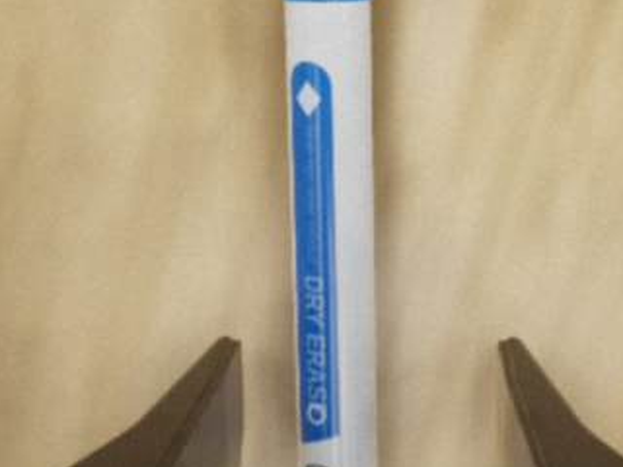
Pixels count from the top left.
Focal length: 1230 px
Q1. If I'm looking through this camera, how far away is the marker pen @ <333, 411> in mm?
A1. 153

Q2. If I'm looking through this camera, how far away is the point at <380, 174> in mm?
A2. 155

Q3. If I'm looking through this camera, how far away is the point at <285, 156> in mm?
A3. 156

